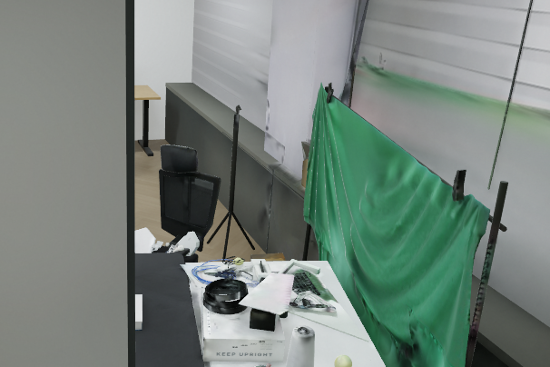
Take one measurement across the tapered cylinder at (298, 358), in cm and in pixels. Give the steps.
True size ~ 10.2 cm
Endpoints: (286, 358), (313, 360)
Size in the image = sqrt((313 - 286)**2 + (360 - 358)**2) = 27 px
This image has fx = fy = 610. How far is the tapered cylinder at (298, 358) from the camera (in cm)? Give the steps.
Distance = focal length * true size / size in the image = 610 * 10.2 / 27 = 230.4 cm
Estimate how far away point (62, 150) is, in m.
0.970
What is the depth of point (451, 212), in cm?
221.7
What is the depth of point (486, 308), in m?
2.952
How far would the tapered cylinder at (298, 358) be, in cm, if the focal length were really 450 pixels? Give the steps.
Distance = focal length * true size / size in the image = 450 * 10.2 / 27 = 170.0 cm
